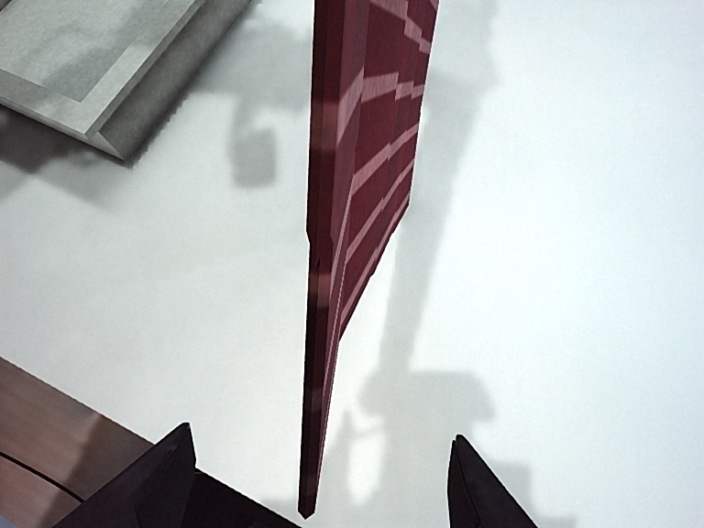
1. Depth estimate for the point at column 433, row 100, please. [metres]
~0.402 metres
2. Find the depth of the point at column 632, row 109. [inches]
~15.1 inches
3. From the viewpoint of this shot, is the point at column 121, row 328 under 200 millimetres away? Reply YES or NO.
NO
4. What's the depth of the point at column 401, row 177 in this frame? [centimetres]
~29.0 centimetres
